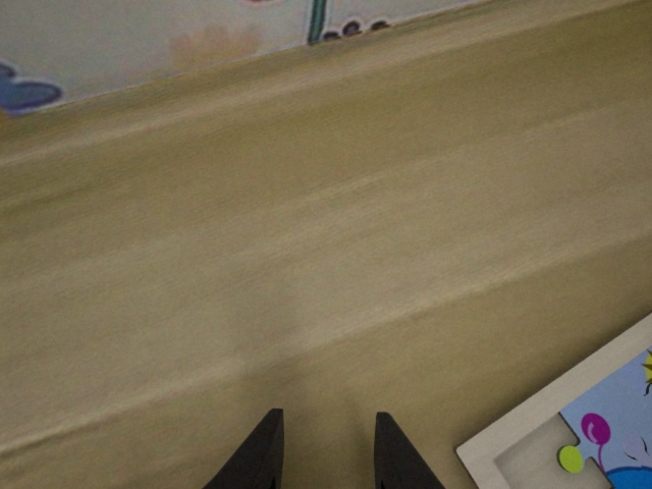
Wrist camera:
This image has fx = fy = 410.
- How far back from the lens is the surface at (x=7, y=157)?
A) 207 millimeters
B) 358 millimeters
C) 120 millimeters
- A
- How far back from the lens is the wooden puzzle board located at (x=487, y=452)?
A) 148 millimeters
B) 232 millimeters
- A
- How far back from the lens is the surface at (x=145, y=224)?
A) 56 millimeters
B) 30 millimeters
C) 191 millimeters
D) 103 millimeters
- C
